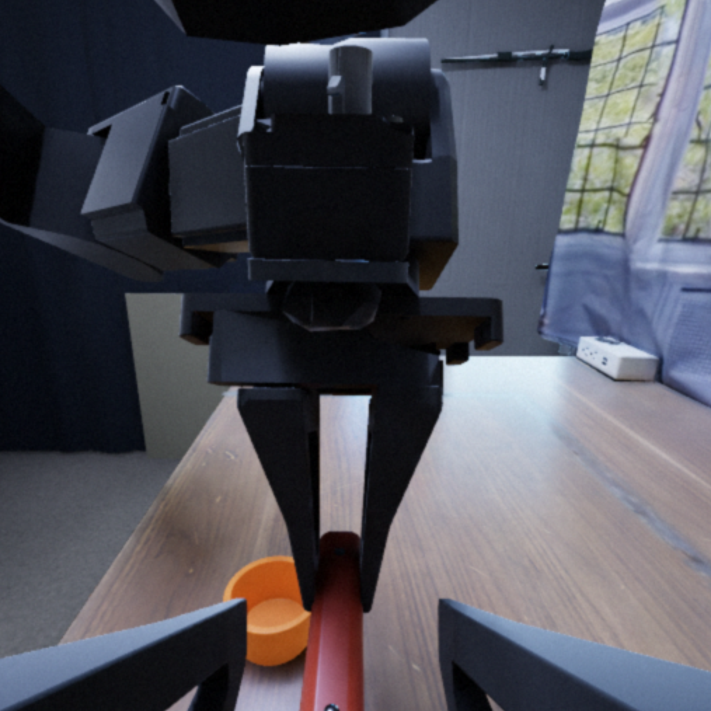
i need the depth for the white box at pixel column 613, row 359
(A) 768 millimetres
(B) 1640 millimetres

(A) 768 millimetres

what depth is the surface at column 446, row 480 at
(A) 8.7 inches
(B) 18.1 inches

(B) 18.1 inches

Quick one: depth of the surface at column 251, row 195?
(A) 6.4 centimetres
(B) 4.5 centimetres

(A) 6.4 centimetres

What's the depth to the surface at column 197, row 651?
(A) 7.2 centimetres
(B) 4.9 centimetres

(A) 7.2 centimetres

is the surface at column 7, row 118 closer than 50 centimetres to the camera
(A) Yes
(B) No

(A) Yes

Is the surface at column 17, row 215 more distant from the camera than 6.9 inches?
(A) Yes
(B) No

(A) Yes

